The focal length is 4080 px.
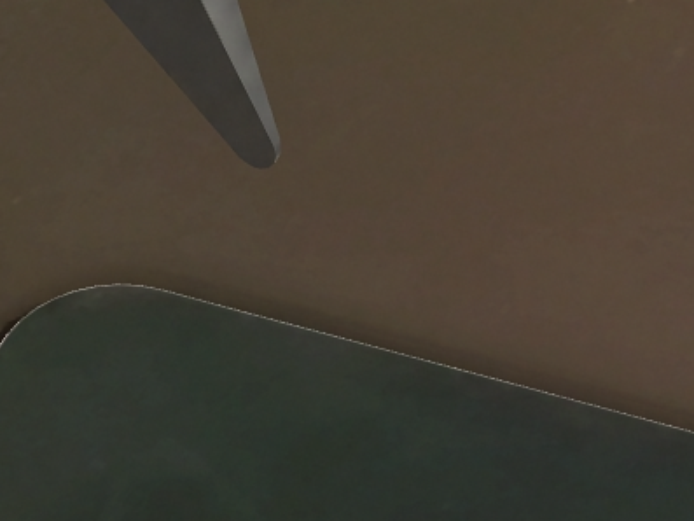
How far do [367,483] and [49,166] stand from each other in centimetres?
9.9

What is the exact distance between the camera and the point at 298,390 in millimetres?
645

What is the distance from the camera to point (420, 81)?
2.326 ft

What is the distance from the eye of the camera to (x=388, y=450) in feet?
2.082

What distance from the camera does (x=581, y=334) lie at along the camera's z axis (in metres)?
0.660

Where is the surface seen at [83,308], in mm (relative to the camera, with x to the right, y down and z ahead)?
(-43, 8, 661)

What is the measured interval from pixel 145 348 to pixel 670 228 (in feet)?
0.300

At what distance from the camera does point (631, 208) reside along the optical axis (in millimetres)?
682

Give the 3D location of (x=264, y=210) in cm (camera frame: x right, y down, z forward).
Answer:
(-1.4, -0.8, 68.5)

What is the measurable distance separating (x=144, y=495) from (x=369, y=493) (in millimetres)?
35

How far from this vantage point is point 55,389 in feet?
2.124

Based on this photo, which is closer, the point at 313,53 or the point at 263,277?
the point at 263,277

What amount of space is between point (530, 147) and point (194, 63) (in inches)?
5.62

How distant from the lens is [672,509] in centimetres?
62.3

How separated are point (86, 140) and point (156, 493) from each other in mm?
92

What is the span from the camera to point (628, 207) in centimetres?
68.2

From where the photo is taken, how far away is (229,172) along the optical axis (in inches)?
27.27

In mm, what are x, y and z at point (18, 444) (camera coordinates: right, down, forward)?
(-51, 29, 638)

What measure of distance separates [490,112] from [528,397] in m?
0.076
